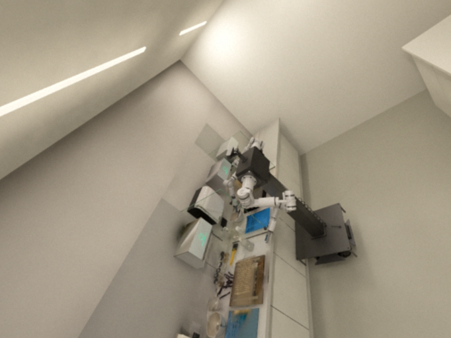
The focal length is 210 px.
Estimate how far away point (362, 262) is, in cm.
201.7
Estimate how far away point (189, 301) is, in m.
1.691
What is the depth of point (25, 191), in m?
1.290
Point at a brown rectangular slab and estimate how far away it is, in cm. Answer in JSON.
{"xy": [260, 286], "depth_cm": 157.3}
